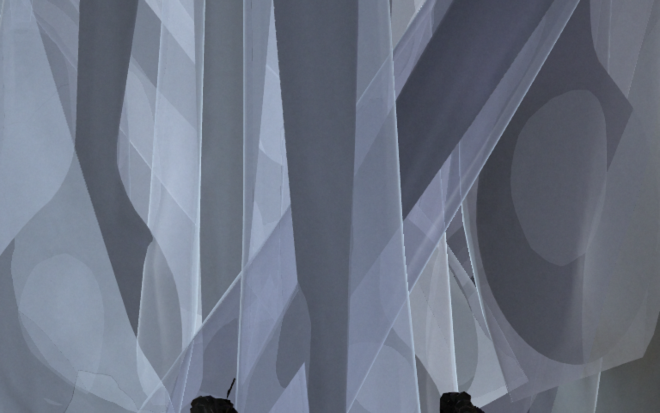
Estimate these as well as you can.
(1) How far away from the viewer does point x=216, y=404 sit, in cm? A rough figure will do. Number only.
Solution: 8
(2) Estimate the camera's range to point x=459, y=394. Measure in cm. A rough figure will do. Number only.
Solution: 9
(3) What is the distance between the camera and point x=449, y=412, in cm? A rough figure will do. Number only.
Solution: 9
(4) What's the camera depth reading for point x=451, y=409, in cm? A rough figure will do. Number only.
Solution: 9
(5) What depth would a depth sensor at the camera report for point x=443, y=403, in cm? A rough figure will do. Number only.
Solution: 9
(6) Camera distance of point x=213, y=408, in cm? A rough figure will do. Number only.
Solution: 8
